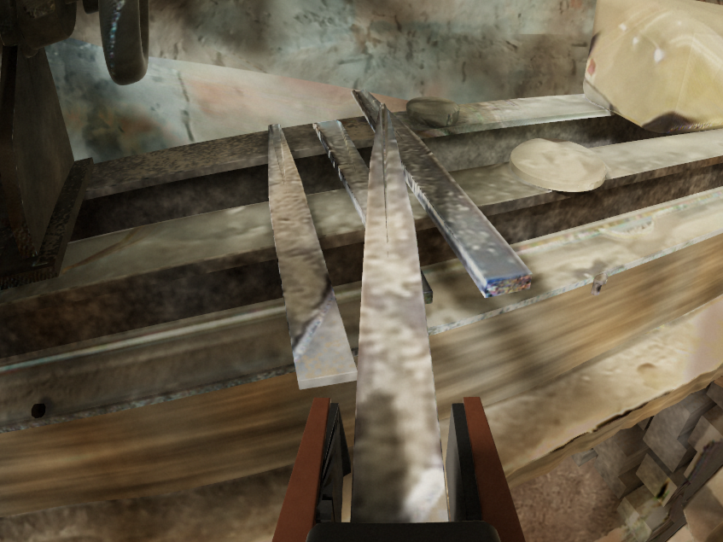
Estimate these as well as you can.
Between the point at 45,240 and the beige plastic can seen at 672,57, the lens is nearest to the point at 45,240.
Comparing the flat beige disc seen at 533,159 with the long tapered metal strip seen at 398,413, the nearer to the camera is the long tapered metal strip.
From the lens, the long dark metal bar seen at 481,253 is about 273mm away.
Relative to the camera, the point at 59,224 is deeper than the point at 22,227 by 60mm.
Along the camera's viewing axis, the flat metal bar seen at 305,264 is 279mm out.
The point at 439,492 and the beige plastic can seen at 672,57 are 486mm apart.
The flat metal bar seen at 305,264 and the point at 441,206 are 97mm apart.
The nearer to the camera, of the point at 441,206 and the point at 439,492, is the point at 439,492.
